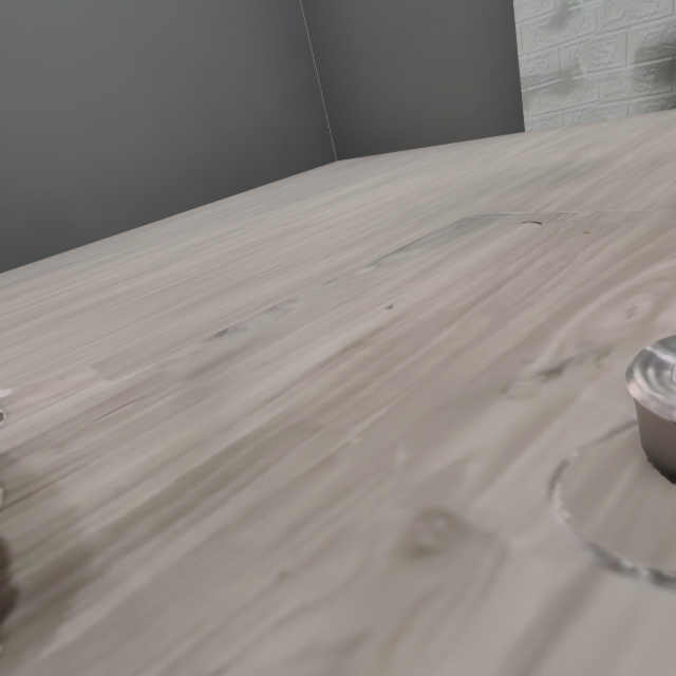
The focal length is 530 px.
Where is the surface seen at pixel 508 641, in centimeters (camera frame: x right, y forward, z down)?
(5.8, 18.0, 10.4)

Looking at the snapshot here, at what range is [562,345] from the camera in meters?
0.352

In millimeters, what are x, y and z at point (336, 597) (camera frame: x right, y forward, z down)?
(-1, 213, 105)

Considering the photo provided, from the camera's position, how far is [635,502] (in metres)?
0.221

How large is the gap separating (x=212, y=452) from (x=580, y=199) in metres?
0.585

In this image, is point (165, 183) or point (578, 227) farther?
point (165, 183)

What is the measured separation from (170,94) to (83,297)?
1009mm

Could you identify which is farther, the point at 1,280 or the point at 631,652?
the point at 1,280

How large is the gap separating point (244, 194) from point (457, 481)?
1610 mm

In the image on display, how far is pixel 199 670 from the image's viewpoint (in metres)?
0.197

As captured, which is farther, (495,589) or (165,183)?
(165,183)

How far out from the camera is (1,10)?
1.297 meters

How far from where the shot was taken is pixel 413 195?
98.7 centimetres

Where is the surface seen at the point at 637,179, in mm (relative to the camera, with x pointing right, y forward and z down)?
(404, 708, -214)

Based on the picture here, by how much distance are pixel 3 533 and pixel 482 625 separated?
275mm

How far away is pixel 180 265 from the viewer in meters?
0.908

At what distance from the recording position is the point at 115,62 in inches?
58.51

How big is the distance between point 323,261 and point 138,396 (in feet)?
1.106

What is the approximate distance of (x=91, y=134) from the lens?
147.1cm

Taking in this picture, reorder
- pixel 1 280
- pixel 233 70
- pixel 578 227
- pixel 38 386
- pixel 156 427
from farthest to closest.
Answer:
pixel 233 70, pixel 1 280, pixel 578 227, pixel 38 386, pixel 156 427

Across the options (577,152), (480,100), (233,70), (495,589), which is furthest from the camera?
(233,70)

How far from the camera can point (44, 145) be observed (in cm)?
140.0

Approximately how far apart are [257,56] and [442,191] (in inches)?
45.73
